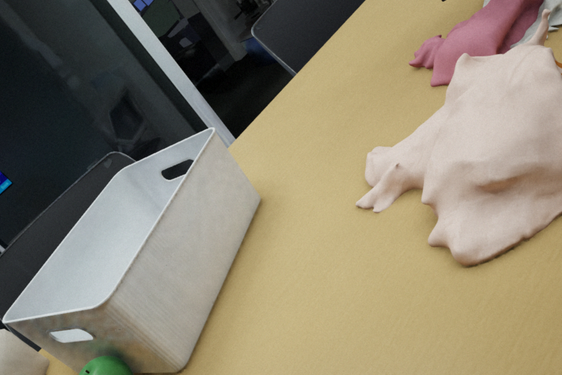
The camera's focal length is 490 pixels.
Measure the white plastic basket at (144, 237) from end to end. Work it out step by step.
Physical size ≈ 42.9 cm
Endpoints: (72, 369), (235, 160)
Apparent size = sqrt((235 - 72)^2 + (369 - 160)^2) = 265 px
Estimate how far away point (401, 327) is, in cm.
49.9
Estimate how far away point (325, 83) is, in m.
1.120
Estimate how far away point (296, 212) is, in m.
0.784
